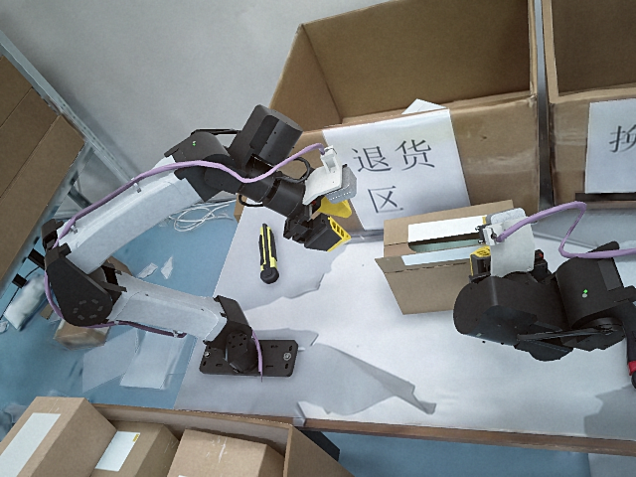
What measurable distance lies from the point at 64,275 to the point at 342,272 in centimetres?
53.6

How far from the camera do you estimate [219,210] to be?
2466 mm

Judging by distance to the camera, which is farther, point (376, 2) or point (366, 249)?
point (376, 2)

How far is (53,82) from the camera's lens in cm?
207.0

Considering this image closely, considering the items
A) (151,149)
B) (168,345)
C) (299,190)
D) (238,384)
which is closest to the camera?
(299,190)

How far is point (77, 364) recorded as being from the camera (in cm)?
217.3

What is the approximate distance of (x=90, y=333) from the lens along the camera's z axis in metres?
2.12

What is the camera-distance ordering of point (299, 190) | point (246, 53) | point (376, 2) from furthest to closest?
1. point (246, 53)
2. point (376, 2)
3. point (299, 190)

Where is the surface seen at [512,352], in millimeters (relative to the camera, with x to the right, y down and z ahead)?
(310, 181, 804)

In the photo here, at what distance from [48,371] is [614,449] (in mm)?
2222

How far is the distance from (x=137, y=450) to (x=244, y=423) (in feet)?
0.85

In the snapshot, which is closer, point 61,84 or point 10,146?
point 10,146

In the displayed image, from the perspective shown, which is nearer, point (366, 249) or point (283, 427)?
point (283, 427)

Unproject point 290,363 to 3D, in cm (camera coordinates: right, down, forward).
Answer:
(-5.0, 22.8, 92.0)

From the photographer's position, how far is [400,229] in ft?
2.80

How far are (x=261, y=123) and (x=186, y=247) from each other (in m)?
1.81

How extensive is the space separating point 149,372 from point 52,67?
50.00 inches

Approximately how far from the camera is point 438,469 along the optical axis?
1.42 m

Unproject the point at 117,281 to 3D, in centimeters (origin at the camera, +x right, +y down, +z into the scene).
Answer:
(-28.8, 6.2, 72.5)

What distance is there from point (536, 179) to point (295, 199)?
16.19 inches

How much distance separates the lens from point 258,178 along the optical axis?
0.58 m

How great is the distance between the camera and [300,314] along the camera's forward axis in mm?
995

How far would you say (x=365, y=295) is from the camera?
3.177ft
